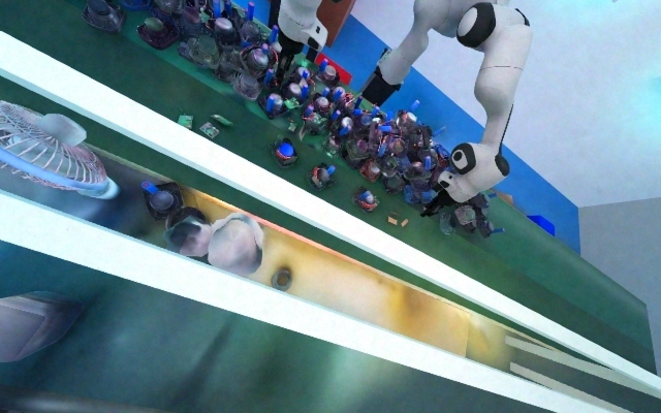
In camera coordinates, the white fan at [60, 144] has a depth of 44 cm.
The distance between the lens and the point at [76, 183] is 44 cm.
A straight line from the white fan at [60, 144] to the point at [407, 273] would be 116 cm long.
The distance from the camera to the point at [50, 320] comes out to 43 cm.
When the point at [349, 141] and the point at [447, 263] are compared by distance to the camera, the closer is the point at [349, 141].
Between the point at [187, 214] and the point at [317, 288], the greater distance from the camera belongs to the point at [317, 288].
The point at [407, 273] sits 96 cm from the camera.
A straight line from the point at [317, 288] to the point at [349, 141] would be 61 cm long.
